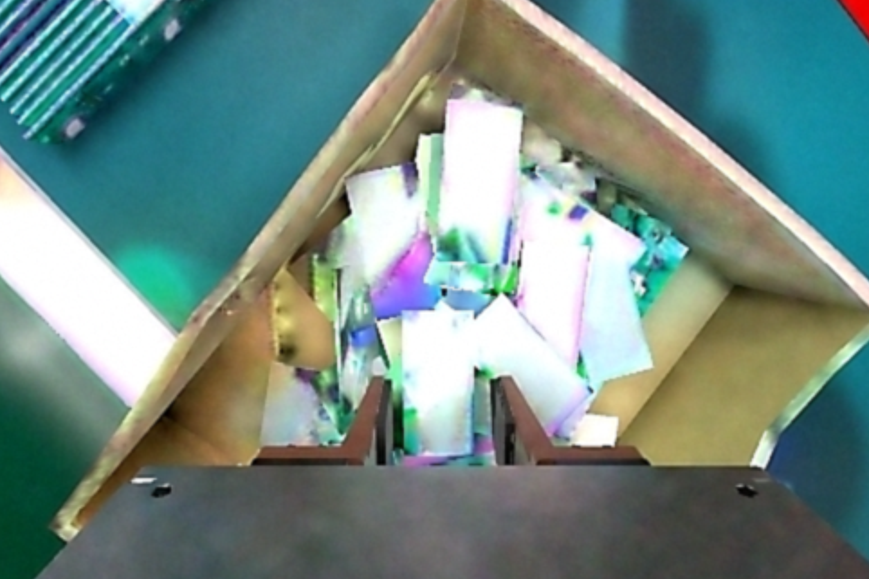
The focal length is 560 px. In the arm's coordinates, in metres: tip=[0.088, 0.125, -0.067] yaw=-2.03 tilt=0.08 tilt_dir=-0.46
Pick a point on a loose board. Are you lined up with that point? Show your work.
Loose board: pixel (449, 376)
Where the gripper would land: (441, 401)
Error right in the image ≈ 0.003 m
Error up in the image ≈ 0.010 m
Image right, in the arm's axes = (cos(yaw), sin(yaw)) = (cos(-2.03), sin(-2.03)) = (-0.443, -0.896)
Image up, in the arm's axes = (-sin(yaw), cos(yaw)) = (0.896, -0.443)
Move = error right × image right + error up × image up = 0.003 × (-0.443, -0.896) + 0.010 × (0.896, -0.443) = (0.008, -0.007) m
Target = tip + move = (0.088, 0.125) + (0.008, -0.007) = (0.096, 0.118) m
Distance to move = √(0.008² + (-0.007)²) = 0.011 m
Lined up (within 0.02 m)? 0.011 < 0.02, so yes
